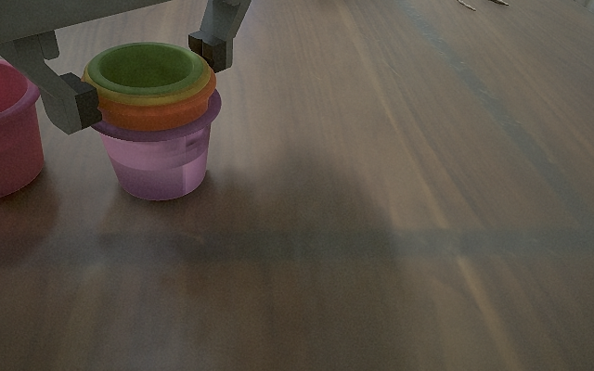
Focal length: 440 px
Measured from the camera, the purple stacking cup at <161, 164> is 207 mm away.
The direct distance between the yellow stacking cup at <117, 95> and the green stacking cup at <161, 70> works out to 47 mm.
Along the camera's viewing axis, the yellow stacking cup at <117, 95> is 182 mm out.
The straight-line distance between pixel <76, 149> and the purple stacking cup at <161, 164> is 76 mm.
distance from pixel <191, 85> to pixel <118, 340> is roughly 109 mm
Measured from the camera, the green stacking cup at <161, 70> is 223 mm away.
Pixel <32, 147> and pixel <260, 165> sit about 117 mm from each other.
